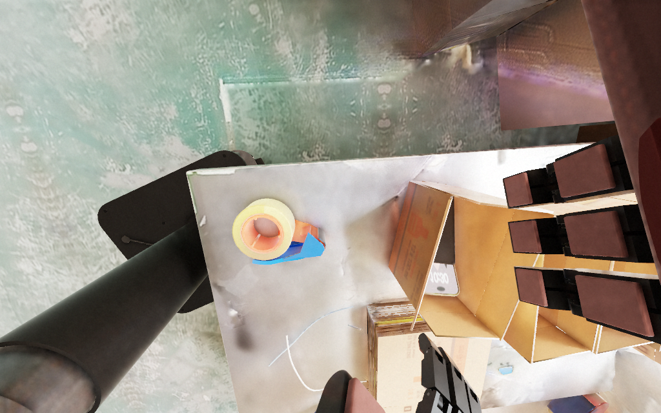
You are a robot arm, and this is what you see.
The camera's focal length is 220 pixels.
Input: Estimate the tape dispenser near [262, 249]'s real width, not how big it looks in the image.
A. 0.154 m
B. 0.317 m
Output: A
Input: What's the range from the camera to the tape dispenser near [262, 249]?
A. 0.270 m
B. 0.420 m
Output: B
